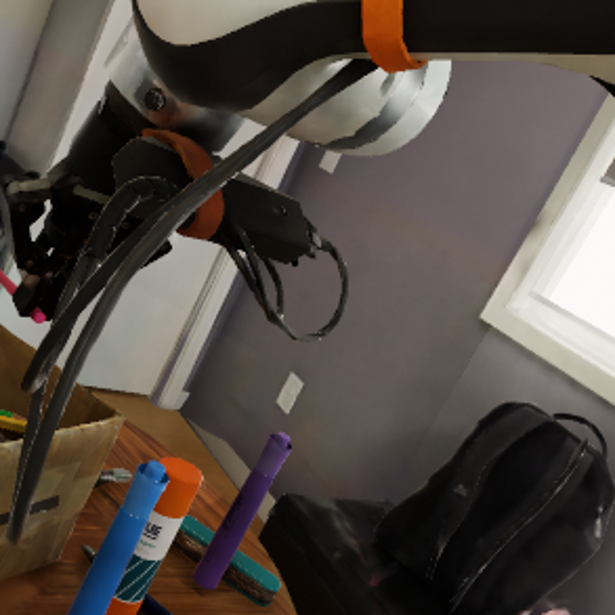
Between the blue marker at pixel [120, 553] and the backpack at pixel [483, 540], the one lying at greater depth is the backpack.
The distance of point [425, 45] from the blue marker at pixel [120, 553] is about 10.9 in.
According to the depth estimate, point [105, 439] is 18.4 in from the camera.
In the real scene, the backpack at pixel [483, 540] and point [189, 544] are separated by 56.6 in, point to point.
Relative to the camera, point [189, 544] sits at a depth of 22.3 in.
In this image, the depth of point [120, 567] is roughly 16.0 in.
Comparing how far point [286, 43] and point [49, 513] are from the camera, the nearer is point [286, 43].
